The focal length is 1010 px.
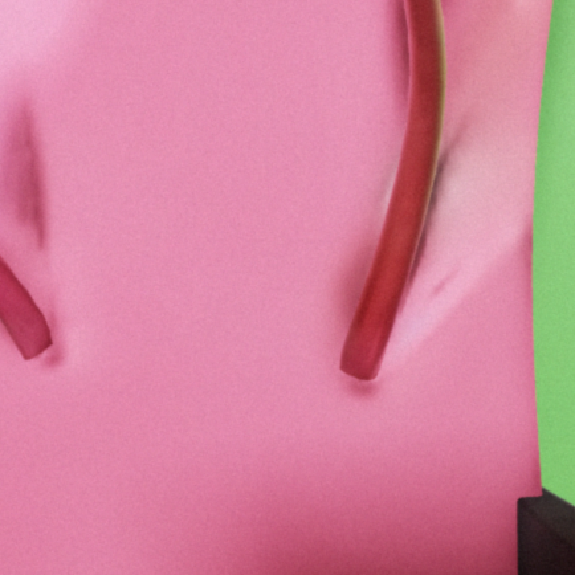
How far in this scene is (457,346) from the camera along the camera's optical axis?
0.328ft

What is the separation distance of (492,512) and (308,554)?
0.019 m

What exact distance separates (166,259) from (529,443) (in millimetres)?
40

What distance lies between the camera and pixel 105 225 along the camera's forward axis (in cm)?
9.5

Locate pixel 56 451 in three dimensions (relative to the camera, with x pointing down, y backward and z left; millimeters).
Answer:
(16, -98, 23)

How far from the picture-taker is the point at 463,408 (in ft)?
0.332

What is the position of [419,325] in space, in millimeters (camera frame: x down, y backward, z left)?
(4, -99, -13)

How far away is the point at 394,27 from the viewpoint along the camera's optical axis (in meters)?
0.094

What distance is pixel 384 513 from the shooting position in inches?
4.01

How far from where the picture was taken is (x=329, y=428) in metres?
0.100

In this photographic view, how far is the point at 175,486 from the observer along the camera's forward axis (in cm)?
9.9

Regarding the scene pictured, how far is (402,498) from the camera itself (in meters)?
0.102

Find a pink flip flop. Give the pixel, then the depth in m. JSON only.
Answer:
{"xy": [261, 78], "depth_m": 0.093}

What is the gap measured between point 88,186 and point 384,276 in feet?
0.094
